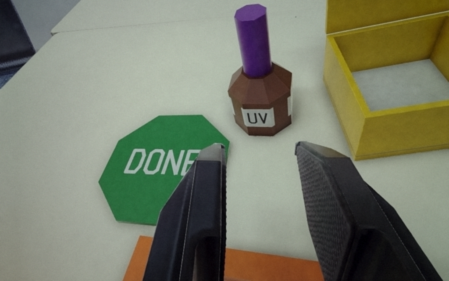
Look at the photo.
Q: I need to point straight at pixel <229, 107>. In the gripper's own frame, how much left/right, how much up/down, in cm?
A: left by 1.7, down by 4.5
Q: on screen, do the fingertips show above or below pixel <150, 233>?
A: above
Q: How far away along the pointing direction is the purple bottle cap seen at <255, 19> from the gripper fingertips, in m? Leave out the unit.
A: 0.081
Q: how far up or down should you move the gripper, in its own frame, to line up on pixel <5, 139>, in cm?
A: down by 8.6
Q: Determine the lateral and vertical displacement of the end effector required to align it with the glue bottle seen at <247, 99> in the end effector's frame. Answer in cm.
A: left by 0.4, down by 1.9
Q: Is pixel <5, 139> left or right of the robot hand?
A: left
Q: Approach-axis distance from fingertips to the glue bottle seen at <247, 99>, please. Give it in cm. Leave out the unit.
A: 8.9
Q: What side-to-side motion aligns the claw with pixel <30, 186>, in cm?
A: left by 17.8
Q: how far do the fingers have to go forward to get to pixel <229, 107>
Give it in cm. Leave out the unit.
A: 13.3
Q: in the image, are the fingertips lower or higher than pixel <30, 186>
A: higher
